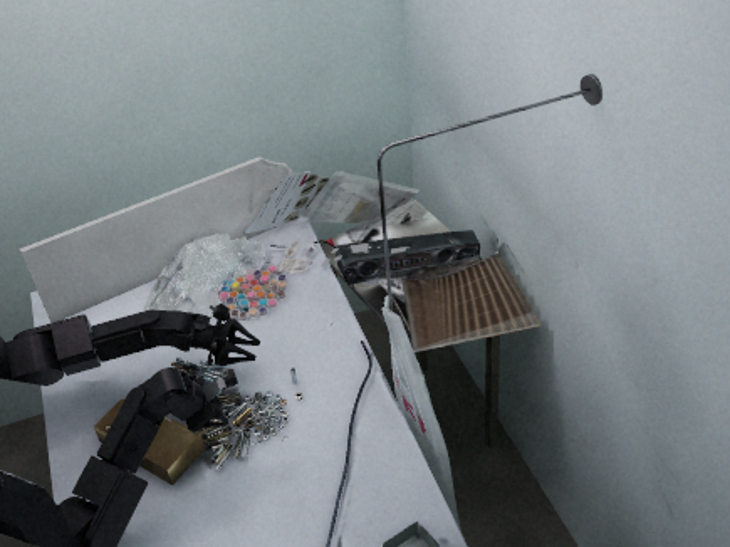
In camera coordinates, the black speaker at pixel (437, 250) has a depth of 2.4m.
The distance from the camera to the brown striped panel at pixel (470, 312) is 2.4m.
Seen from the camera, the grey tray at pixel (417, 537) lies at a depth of 1.8m.
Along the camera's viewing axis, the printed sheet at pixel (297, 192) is 2.6m out.
